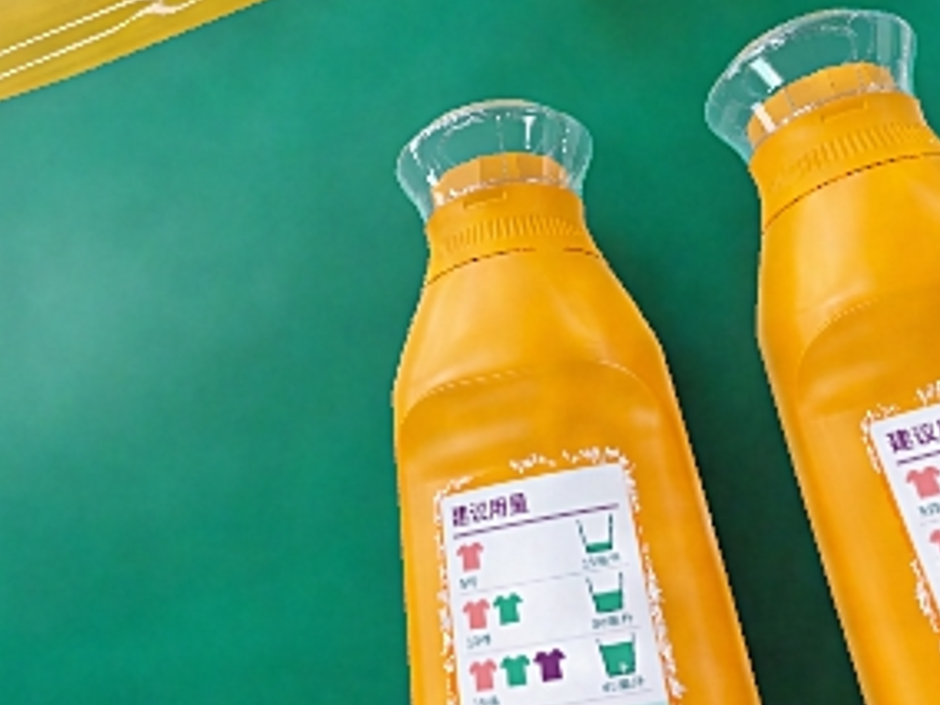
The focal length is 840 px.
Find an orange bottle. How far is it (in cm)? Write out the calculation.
Location: (508, 422)
Endpoints: (400, 487), (694, 468)
Size in the image = √((694 - 400)² + (487 - 468)²) = 295 px
Real size ≈ 7.7 cm
Depth = focal length × real size / size in the image = 840 × 7.7 / 295 = 21.9 cm
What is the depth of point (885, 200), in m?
0.20
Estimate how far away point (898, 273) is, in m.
0.19
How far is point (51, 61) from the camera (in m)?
0.39
